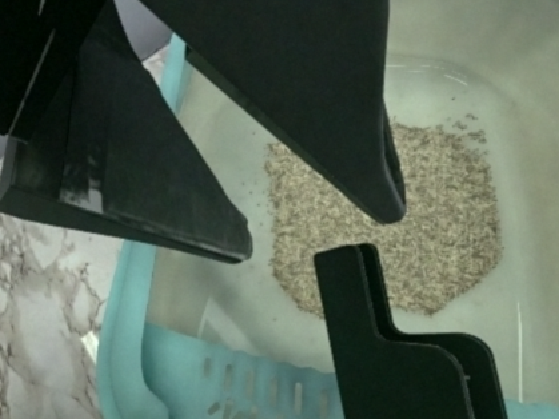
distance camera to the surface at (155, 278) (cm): 24.2
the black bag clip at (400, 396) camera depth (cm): 10.3
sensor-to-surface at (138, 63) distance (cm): 10.4
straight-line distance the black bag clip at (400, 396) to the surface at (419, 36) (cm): 41.9
